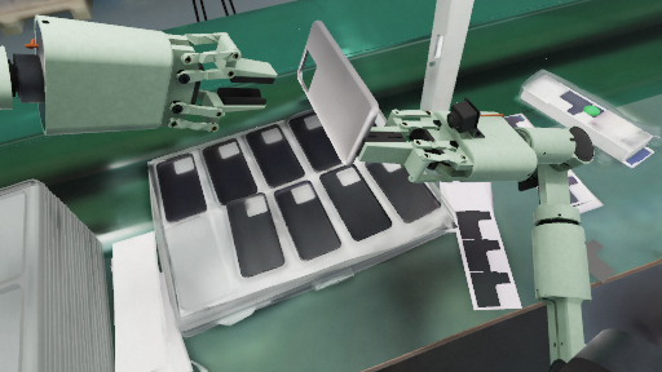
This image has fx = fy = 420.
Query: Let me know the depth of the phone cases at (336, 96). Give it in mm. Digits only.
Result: 442
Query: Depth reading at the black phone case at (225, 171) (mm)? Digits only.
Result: 886
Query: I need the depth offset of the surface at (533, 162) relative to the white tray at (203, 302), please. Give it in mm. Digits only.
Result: -240
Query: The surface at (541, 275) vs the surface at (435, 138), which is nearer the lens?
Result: surface at (435, 138)
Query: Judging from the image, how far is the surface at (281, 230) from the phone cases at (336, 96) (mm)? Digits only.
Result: 393
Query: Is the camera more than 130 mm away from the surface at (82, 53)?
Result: yep
